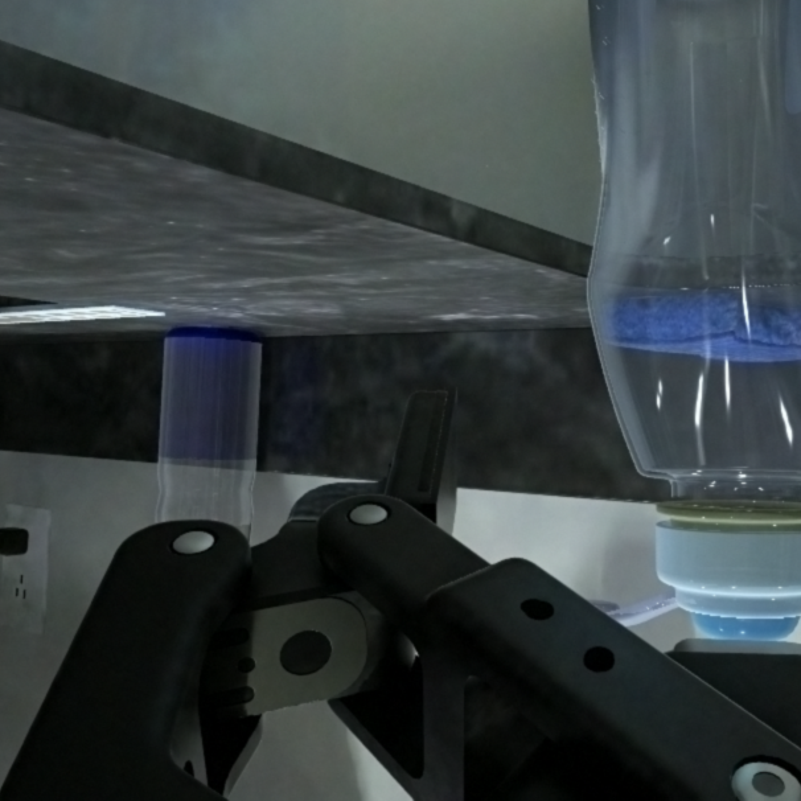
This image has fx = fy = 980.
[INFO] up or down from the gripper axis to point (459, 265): down
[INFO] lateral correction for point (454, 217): left
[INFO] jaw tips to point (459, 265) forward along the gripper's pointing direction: 0.203 metres
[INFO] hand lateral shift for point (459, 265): 0.057 metres left
